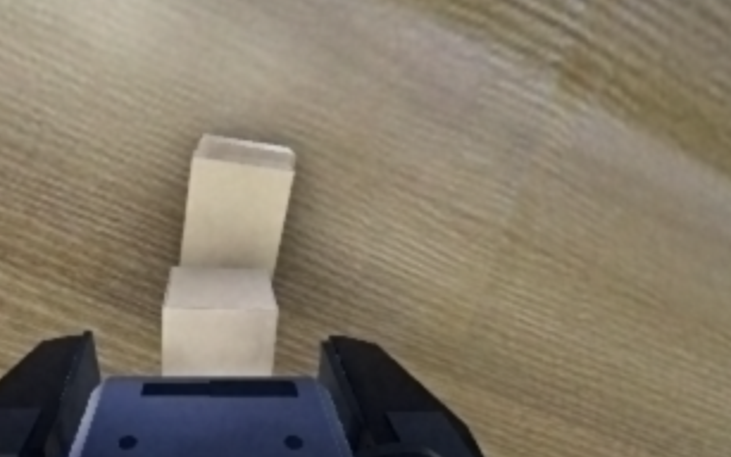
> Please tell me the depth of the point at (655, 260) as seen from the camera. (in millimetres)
229 millimetres.
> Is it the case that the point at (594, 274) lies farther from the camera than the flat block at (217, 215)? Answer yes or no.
Yes.
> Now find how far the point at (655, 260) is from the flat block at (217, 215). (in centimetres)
16.6 centimetres.
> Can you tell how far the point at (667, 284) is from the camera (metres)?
0.234 metres.
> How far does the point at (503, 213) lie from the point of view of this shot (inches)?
8.1 inches.
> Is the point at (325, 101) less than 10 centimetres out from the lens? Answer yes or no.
No.
